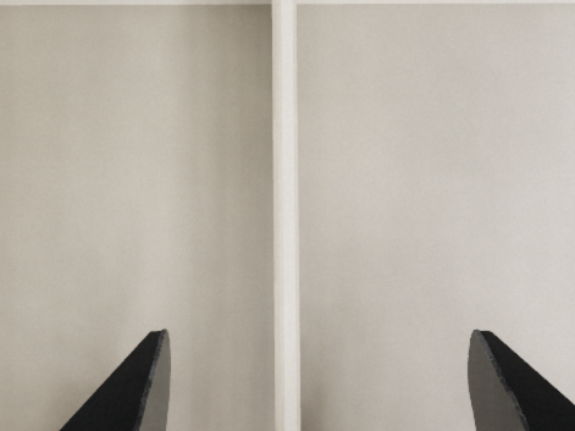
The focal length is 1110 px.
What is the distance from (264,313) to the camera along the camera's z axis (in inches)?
6.64

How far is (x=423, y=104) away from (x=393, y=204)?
0.64 inches

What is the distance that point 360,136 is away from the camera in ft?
0.56

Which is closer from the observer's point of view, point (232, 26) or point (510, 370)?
point (510, 370)

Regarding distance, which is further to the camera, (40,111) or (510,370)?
(40,111)

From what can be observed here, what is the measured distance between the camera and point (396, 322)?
0.554 ft

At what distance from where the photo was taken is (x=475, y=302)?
16.9 cm

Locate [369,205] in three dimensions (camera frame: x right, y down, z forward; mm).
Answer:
(13, -1, 171)

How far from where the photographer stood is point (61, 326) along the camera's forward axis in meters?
0.17

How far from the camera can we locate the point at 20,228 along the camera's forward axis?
0.555 ft

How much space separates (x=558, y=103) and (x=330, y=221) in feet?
0.13

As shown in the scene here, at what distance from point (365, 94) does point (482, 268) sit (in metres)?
0.03

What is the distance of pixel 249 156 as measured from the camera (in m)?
0.17

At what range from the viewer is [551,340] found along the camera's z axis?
169mm

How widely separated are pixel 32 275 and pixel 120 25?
0.04 meters

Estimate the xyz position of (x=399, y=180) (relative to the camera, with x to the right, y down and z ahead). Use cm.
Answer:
(1.7, -0.5, 17.1)

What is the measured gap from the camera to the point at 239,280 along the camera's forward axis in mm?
169

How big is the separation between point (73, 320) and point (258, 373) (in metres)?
0.03

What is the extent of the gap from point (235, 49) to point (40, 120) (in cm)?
3.2

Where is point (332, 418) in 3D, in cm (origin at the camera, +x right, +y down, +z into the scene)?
(0.7, 3.1, 16.7)
